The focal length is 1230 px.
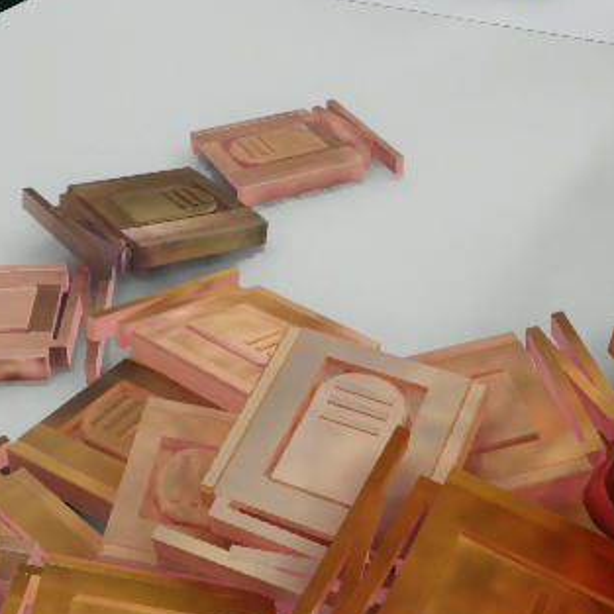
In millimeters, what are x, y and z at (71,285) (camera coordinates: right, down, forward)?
(-41, -4, 215)

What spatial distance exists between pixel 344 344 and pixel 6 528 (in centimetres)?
5.1

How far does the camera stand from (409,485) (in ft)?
0.50

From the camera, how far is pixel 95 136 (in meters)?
0.28

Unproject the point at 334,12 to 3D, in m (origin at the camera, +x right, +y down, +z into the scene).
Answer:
(0.008, -0.082, 0.340)

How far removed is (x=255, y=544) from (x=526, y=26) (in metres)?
0.21

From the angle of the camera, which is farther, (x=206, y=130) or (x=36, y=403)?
(x=206, y=130)

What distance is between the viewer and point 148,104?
0.29 metres

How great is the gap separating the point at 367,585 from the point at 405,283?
9.3cm

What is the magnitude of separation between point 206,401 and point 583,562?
0.219ft

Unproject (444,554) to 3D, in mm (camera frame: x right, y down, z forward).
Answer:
(15, 28, 141)

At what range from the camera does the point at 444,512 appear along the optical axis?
5.68 inches

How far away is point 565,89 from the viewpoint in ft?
0.97

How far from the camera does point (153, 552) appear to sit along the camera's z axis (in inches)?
6.06

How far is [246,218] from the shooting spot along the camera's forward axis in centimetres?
23.2

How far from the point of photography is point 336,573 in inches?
5.59

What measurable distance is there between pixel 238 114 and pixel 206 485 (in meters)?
0.15

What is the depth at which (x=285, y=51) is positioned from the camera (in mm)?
316

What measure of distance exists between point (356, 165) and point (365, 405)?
0.337ft
